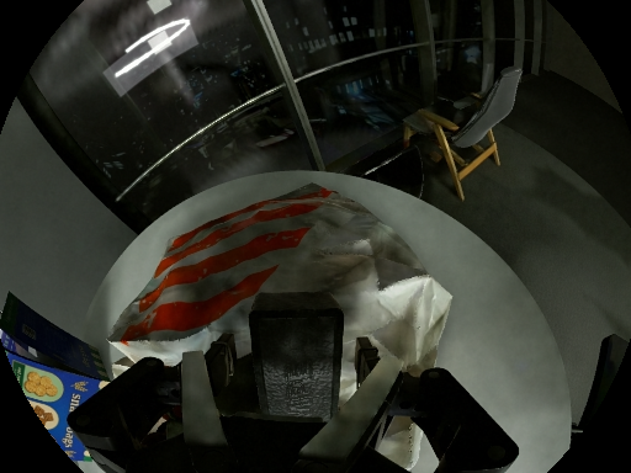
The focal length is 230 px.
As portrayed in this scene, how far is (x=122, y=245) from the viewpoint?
1.065 m

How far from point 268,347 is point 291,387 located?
3.1 cm

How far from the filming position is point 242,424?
2.11 inches

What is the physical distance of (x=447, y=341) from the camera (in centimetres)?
17.0

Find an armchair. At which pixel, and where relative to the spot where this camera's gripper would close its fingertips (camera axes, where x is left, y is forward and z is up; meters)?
(470, 129), offset (-1.000, 0.978, 0.751)

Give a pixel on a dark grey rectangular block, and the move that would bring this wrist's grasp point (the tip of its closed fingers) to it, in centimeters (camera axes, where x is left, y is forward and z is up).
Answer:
(282,347), offset (0.4, -2.6, 1.1)

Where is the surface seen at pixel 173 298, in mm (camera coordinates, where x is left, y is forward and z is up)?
(113, 152, -49)

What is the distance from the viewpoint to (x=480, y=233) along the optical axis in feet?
4.204

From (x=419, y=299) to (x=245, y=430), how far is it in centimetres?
14.0

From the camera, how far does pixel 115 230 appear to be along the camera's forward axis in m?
1.045

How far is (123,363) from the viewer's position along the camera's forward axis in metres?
0.147

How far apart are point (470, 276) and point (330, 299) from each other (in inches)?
6.64

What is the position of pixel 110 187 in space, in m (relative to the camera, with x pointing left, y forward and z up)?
(1.524, 1.183, 0.362)

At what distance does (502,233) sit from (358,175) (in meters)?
1.235

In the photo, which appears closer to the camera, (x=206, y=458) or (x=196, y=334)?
(x=206, y=458)

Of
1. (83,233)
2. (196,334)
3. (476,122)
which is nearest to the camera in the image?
(196,334)

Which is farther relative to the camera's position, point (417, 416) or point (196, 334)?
point (196, 334)

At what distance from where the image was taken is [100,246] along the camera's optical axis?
85.7 centimetres

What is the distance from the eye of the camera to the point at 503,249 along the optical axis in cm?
115.9
